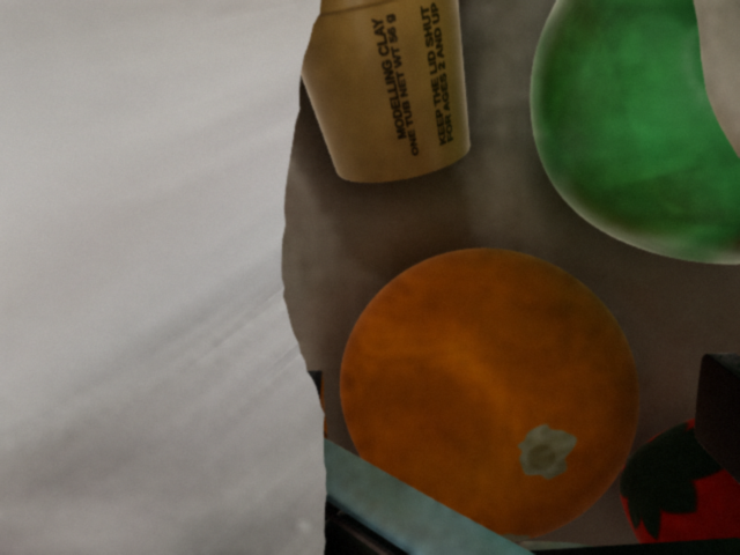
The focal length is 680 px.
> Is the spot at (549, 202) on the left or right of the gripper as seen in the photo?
right
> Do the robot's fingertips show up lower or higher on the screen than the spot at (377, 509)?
higher
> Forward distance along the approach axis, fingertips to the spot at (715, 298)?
around 4.7 centimeters
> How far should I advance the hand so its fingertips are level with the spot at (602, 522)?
around 4.4 centimeters
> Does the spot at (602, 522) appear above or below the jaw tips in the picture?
below
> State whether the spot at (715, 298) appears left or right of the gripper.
right
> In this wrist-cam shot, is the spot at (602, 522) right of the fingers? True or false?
true
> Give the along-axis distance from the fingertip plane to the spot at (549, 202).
around 4.7 centimeters
